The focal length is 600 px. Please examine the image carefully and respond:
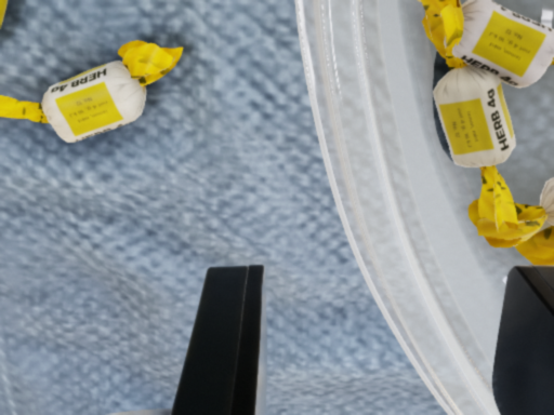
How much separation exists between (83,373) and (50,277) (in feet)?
0.121

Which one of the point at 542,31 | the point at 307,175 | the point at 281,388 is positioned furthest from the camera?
the point at 281,388

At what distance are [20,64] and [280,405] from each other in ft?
0.443

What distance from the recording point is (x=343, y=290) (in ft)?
0.613

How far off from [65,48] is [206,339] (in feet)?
0.393

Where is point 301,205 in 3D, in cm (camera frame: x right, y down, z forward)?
(0.7, 0.0, 17.7)

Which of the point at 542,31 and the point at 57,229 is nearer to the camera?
the point at 542,31

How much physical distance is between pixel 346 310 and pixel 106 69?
0.333 ft

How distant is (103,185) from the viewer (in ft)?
0.567

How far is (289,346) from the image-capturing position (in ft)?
0.629

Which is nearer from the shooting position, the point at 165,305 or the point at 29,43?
the point at 29,43

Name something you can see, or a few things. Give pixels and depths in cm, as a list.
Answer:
- wrapped candy [461,120]: 14.7 cm

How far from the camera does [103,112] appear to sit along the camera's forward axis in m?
0.152

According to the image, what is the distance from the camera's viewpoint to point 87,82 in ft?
0.490

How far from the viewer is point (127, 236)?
7.18 inches

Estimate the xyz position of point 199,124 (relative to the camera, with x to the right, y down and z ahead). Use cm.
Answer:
(-2.1, -2.3, 16.6)

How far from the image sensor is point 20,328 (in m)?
0.200

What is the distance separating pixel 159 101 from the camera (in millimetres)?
166
